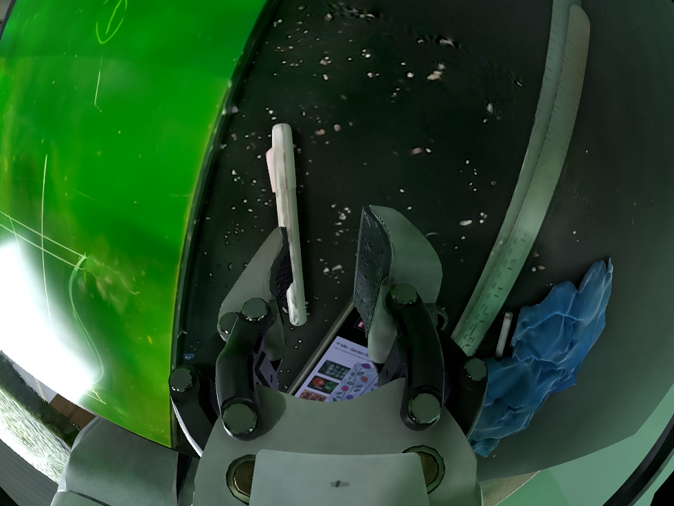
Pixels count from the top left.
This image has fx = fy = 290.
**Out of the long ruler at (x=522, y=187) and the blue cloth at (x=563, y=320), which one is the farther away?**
The blue cloth.

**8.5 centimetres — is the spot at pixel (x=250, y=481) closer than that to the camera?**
Yes.

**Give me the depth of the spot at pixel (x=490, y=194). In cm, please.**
18.7 centimetres.

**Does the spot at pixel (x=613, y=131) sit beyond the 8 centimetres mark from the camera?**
Yes.

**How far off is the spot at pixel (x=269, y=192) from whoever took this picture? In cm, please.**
17.6 centimetres.

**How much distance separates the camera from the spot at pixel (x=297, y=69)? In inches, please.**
6.0 inches.

